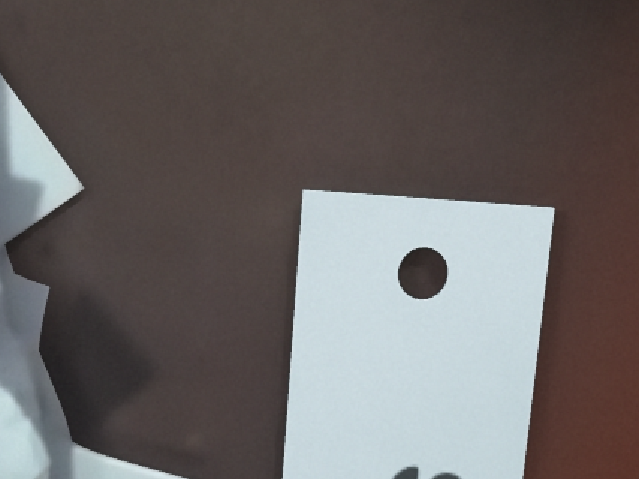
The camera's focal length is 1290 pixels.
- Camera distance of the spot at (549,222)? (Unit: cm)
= 17.4
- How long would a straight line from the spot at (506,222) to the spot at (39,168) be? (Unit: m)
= 0.063
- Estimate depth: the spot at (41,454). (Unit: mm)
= 176
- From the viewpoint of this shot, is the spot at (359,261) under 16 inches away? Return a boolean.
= true
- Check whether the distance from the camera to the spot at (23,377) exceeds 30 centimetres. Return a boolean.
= false
